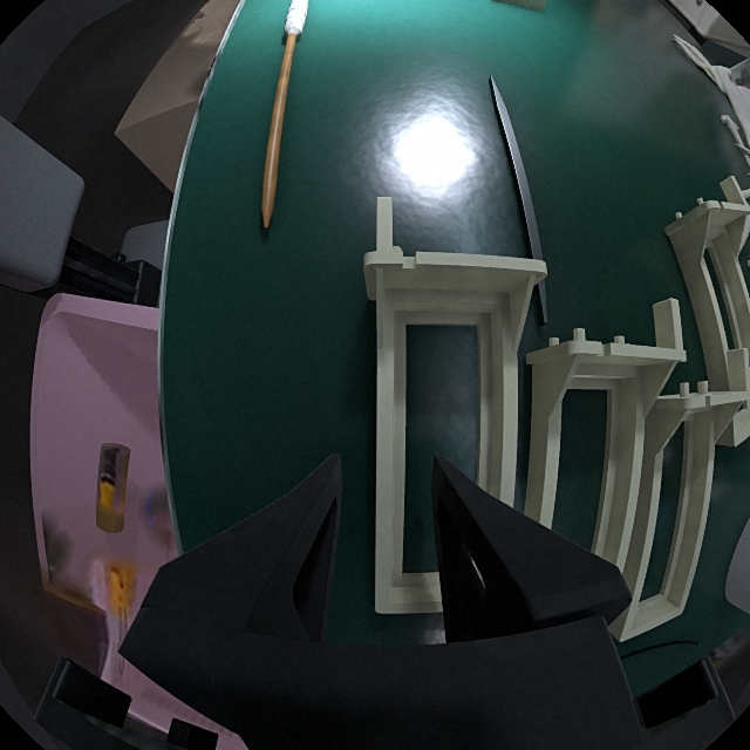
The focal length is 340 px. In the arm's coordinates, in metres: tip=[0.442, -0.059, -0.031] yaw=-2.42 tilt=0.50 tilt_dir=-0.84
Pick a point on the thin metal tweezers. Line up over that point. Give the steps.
Thin metal tweezers: pixel (502, 110)
Where the gripper would land: (387, 467)
Error right in the picture ≈ 0.062 m
Error up in the picture ≈ 0.175 m
Picture right, in the arm's axes = (cos(yaw), sin(yaw)) = (cos(-2.42), sin(-2.42)) = (-0.751, -0.661)
Picture up, in the arm's axes = (-sin(yaw), cos(yaw)) = (0.661, -0.751)
Move = error right × picture right + error up × picture up = 0.062 × (-0.751, -0.661) + 0.175 × (0.661, -0.751) = (0.069, -0.172) m
Goal = tip + move = (0.442, -0.059) + (0.069, -0.172) = (0.511, -0.231) m
Distance to move = √(0.069² + (-0.172)²) = 0.185 m
Lined up already (within 0.02 m)? 0.185 ≥ 0.02, so no
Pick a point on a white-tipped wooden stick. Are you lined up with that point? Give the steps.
White-tipped wooden stick: pixel (299, 20)
Where the gripper would land: (387, 467)
Error right in the picture ≈ -0.060 m
Error up in the picture ≈ 0.279 m
Picture right, in the arm's axes = (cos(yaw), sin(yaw)) = (cos(-2.42), sin(-2.42)) = (-0.751, -0.661)
Picture up, in the arm's axes = (-sin(yaw), cos(yaw)) = (0.661, -0.751)
Move = error right × picture right + error up × picture up = -0.060 × (-0.751, -0.661) + 0.279 × (0.661, -0.751) = (0.229, -0.170) m
Goal = tip + move = (0.442, -0.059) + (0.229, -0.170) = (0.671, -0.229) m
Distance to move = √(0.229² + (-0.170)²) = 0.285 m
Lined up (within 0.02 m)? 0.285 ≥ 0.02, so no
